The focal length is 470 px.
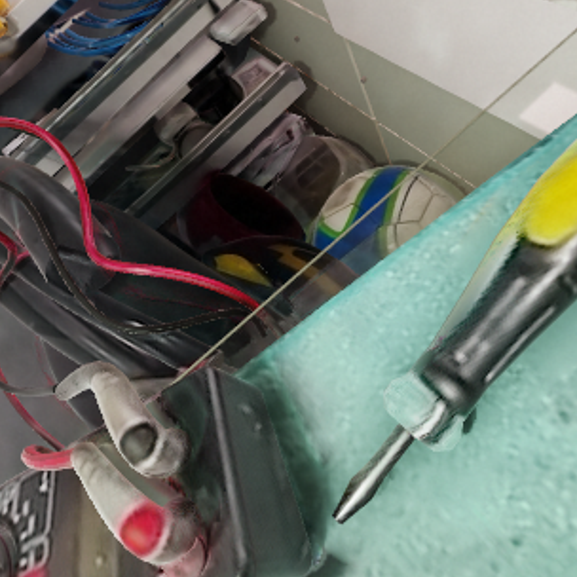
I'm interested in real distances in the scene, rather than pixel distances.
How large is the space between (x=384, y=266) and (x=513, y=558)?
0.08 m

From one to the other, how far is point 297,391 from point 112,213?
0.30 metres

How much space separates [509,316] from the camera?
0.12m

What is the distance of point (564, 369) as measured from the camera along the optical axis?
12.5cm

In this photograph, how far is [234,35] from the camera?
509mm

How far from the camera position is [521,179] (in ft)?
0.48

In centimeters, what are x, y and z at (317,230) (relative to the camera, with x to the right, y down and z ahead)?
(3.3, -7.0, 53.5)

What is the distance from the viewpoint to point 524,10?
0.26 m

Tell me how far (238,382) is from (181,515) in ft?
0.15

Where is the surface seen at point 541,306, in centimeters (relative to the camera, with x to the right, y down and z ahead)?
(6.1, 0.4, 11.5)

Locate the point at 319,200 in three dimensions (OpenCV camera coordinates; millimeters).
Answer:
(44, -129, 658)

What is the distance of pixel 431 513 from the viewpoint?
12.6 centimetres

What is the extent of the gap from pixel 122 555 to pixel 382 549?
0.07 metres

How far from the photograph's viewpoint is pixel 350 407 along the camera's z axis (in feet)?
0.47

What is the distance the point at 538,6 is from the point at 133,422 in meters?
0.29

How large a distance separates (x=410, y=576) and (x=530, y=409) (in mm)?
52

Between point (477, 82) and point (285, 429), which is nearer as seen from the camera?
point (285, 429)

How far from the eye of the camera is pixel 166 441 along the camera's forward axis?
108 millimetres

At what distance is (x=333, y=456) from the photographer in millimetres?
140
